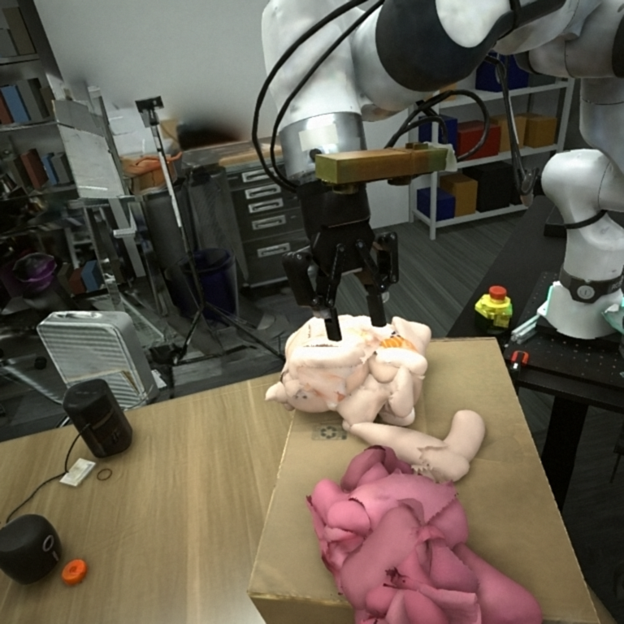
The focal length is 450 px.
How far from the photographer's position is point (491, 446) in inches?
23.67

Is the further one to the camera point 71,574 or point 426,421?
point 71,574

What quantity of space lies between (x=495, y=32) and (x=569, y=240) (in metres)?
0.683

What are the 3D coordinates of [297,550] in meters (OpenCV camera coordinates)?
(-0.016, 0.271, 0.512)

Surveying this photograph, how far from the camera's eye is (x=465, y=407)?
0.664 meters

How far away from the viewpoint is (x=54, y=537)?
79.7 centimetres

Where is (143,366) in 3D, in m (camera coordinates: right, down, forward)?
(-0.772, 0.248, 2.062)

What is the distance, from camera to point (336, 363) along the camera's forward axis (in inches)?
24.77

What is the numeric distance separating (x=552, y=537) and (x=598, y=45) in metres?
0.630

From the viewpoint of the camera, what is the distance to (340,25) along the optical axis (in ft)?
1.411

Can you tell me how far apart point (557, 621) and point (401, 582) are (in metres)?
0.180

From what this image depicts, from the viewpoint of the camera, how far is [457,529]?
432mm

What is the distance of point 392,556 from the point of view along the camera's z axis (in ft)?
1.278

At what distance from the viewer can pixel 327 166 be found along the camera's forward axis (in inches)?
14.87

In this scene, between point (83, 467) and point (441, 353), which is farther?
point (83, 467)

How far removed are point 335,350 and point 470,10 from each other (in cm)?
41.3
